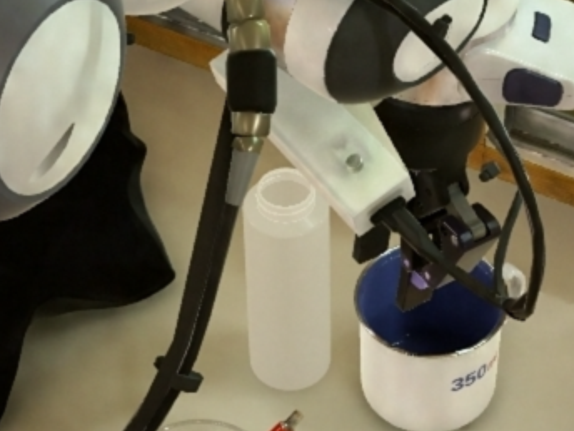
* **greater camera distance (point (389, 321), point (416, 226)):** Point (389, 321)
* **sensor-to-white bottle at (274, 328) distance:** 1.52 m
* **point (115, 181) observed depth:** 1.62 m
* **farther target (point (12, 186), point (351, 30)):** Point (351, 30)
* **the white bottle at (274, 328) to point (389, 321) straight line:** 0.09 m
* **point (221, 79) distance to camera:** 1.28 m
